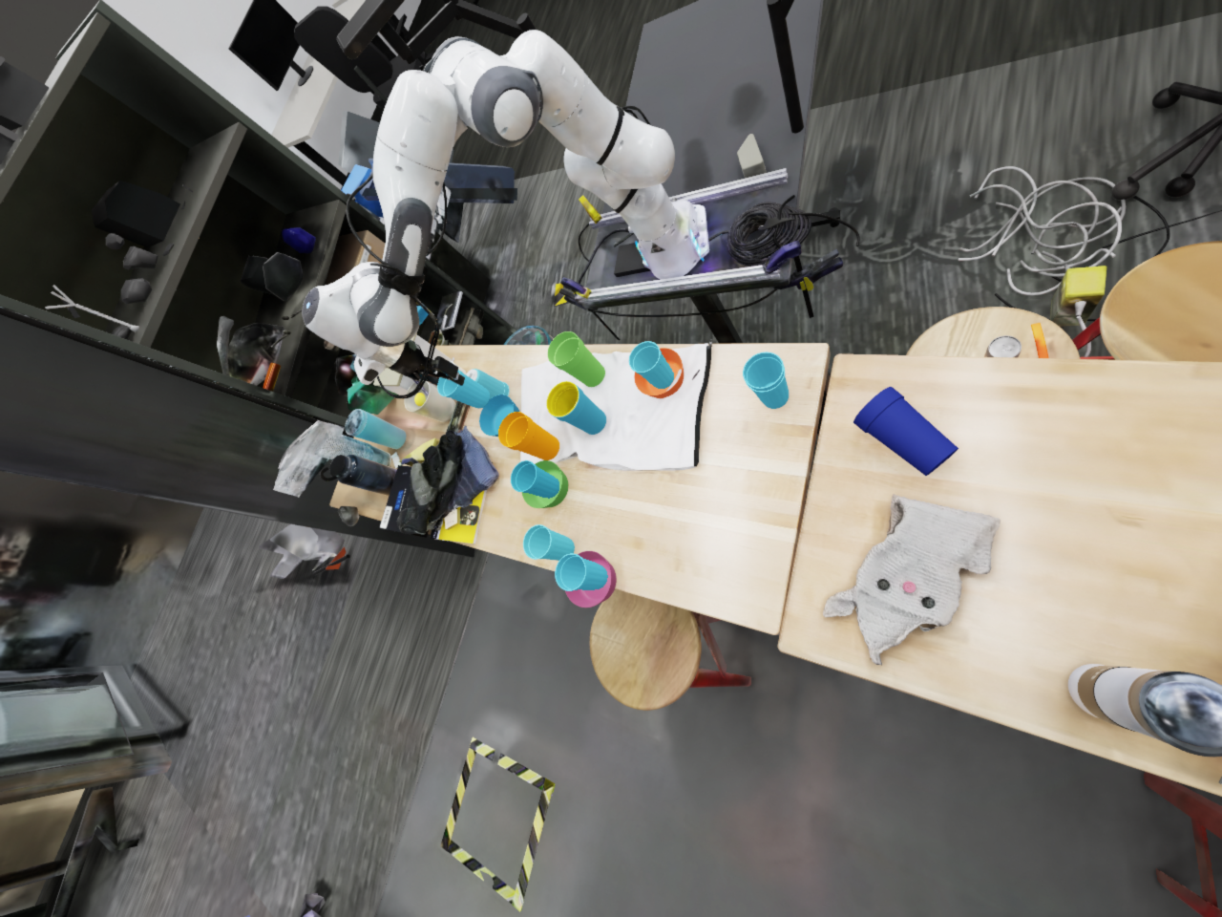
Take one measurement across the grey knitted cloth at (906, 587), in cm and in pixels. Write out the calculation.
True span: about 27.2 cm
Endpoints: (868, 649), (956, 509)
Span in the image = sqrt((956 - 868)^2 + (649 - 509)^2) = 165 px
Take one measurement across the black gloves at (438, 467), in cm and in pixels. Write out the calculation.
True span: about 29.6 cm
Endpoints: (421, 534), (449, 430)
Span in the image = sqrt((449 - 421)^2 + (534 - 430)^2) = 108 px
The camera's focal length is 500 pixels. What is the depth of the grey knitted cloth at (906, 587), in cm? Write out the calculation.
Distance from the camera = focal length * true span / span in the image = 500 * 27.2 / 165 = 82.4 cm
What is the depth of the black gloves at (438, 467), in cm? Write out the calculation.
Distance from the camera = focal length * true span / span in the image = 500 * 29.6 / 108 = 137.0 cm
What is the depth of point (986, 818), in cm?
142.1
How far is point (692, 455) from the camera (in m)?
1.07
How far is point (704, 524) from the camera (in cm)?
103.2
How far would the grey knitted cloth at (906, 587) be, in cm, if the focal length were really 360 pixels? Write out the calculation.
Distance from the camera = focal length * true span / span in the image = 360 * 27.2 / 165 = 59.3 cm
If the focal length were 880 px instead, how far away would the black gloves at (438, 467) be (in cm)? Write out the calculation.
Distance from the camera = focal length * true span / span in the image = 880 * 29.6 / 108 = 241.2 cm
